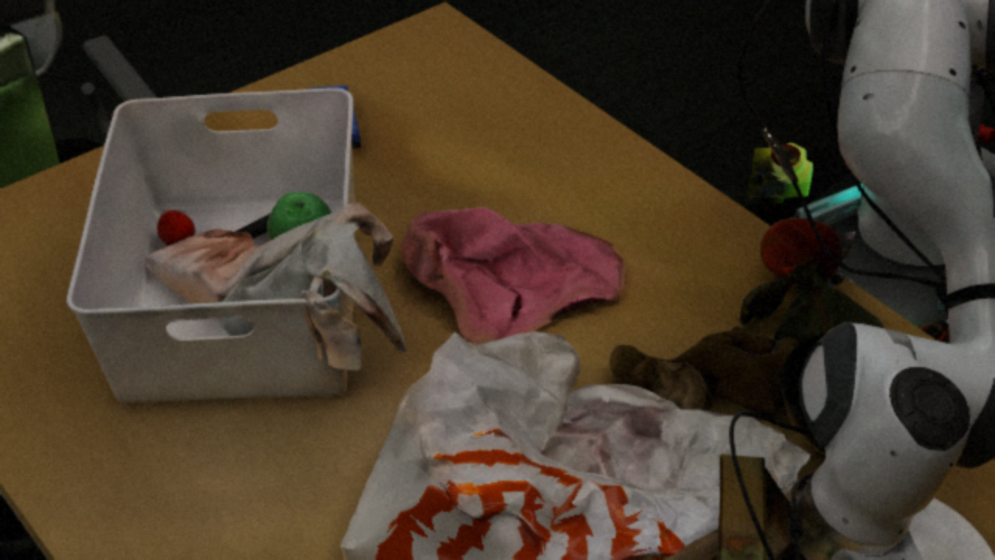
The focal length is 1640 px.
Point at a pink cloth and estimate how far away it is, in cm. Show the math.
Location: (464, 249)
Edges: (419, 280), (623, 263)
Apparent size = √((623 - 419)² + (280 - 263)²) = 205 px
Real size ≈ 24.2 cm
Distance from the camera = focal length · real size / apparent size = 1640 · 24.2 / 205 = 193.6 cm
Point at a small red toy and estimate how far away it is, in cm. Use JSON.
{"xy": [171, 229], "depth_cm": 195.5}
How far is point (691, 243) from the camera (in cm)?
196.4
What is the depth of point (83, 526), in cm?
166.6
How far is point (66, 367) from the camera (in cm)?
184.4
